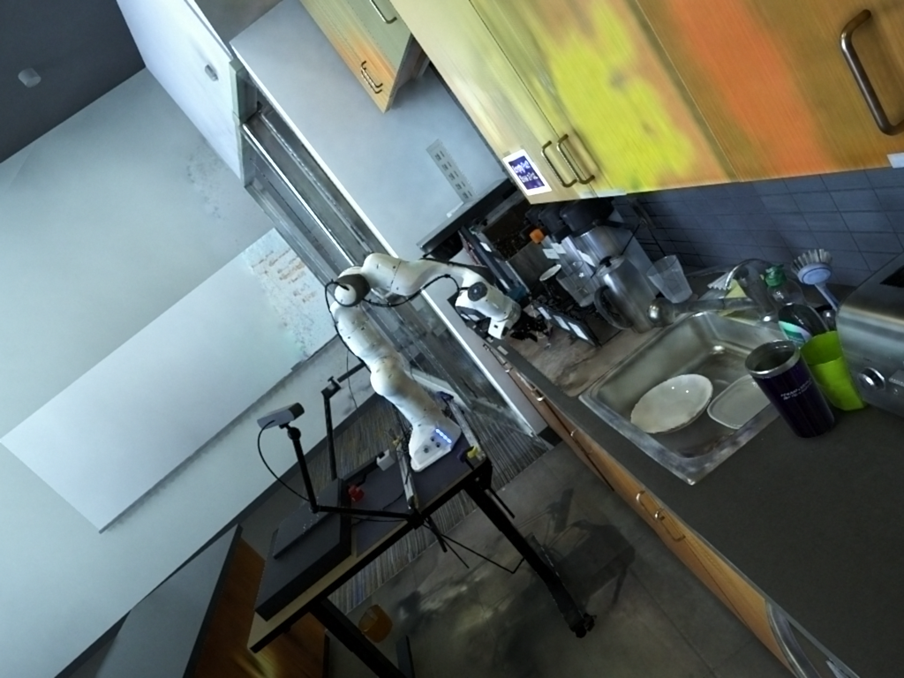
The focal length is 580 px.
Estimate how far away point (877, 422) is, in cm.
91.9
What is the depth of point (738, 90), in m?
0.657
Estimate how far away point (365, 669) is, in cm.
267.2
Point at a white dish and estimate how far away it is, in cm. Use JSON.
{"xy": [679, 403], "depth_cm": 149.5}
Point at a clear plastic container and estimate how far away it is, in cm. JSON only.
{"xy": [576, 280], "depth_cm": 171.9}
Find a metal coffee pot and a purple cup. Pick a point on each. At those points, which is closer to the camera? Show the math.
Metal coffee pot: at (630, 305), depth ~ 159.4 cm
Purple cup: at (792, 386), depth ~ 93.1 cm
Comparison: 93.1 < 159.4
Closer: purple cup
